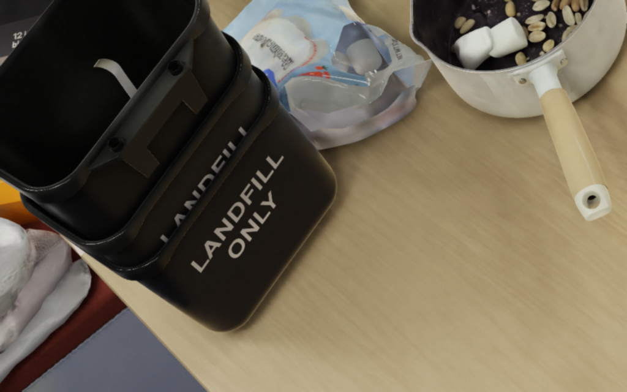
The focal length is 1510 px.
Which is the far one, the marshmallow located at (x=467, y=48) or the spot at (x=170, y=149)?
=> marshmallow located at (x=467, y=48)
Estimate how far from the lens the landfill bin located at (x=147, y=239) is. Use inches. Just the number.
=> 43.7
what is distance of the spot at (x=278, y=161) to the camera
Use inches. Just the number.
=> 46.5
Is distance camera to the spot at (x=460, y=57) smaller than 31 in?
=> no
What's the camera's distance to the spot at (x=217, y=176) (inches)? Just the number.
=> 44.5
Estimate the distance that separates the spot at (x=145, y=272) and the landfill bin located at (x=147, y=239). Use inches. Just the number.
=> 1.2
The spot at (x=198, y=245) — depth (inches)? Just the number.
=> 45.4
